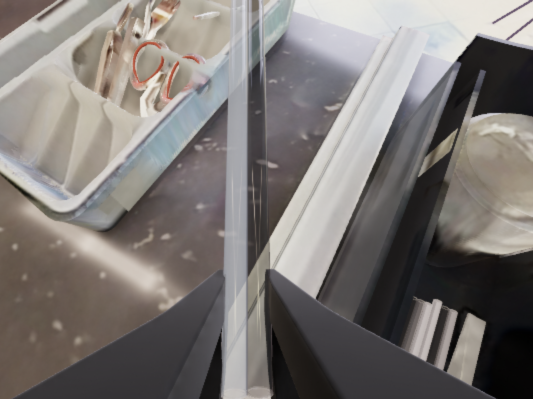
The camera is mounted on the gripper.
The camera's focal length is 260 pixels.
Operator: how far r the fingers from the metal rail @ (329, 204)
Write numbers in words.
Robot: Eighteen centimetres
Operator: To aim at the scissors @ (150, 93), where should the TCP go, across and up or down? Write numbers in words.
Robot: Left ten centimetres, up seven centimetres
Operator: Give the lateral move that would center the gripper on the spot at (495, 301). Write numbers in words.
Robot: Right twenty-one centimetres
